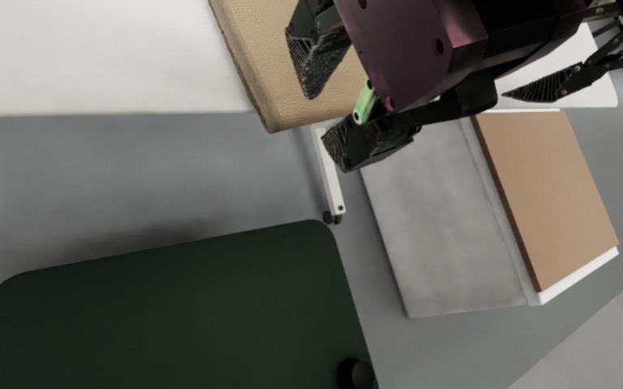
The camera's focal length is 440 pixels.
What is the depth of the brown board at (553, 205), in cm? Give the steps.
Real size ≈ 47.3 cm
Endpoints: (518, 111), (578, 269)
Size in the image = √((578 − 518)² + (269 − 111)²) = 169 px
Depth = focal length × real size / size in the image = 440 × 47.3 / 169 = 123.1 cm
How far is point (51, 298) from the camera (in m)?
0.60
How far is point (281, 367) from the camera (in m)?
0.77
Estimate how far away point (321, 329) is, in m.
0.84
